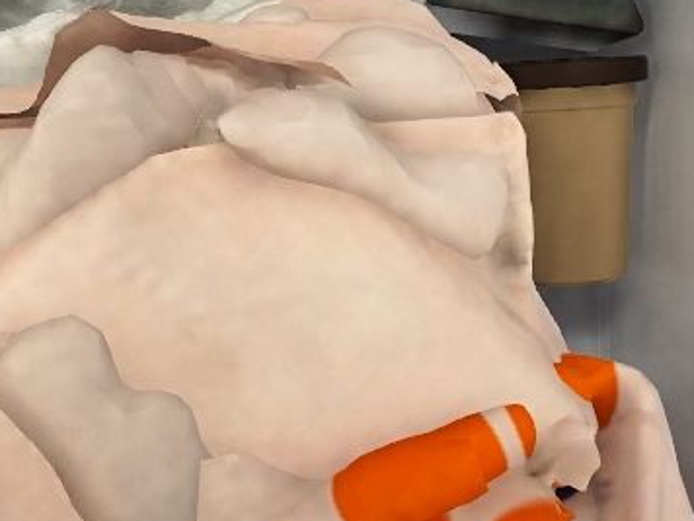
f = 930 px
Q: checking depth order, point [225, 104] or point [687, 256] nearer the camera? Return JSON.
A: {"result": "point [225, 104]"}
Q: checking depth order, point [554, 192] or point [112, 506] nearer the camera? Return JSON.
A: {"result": "point [112, 506]"}
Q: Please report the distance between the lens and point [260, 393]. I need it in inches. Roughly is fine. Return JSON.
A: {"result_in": 6}
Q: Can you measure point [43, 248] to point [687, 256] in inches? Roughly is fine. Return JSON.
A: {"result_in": 6}
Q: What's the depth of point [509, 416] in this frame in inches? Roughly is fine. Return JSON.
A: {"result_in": 6}
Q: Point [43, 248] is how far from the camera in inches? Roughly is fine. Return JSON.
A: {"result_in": 6}
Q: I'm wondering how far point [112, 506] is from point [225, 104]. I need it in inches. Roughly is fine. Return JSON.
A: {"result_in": 3}
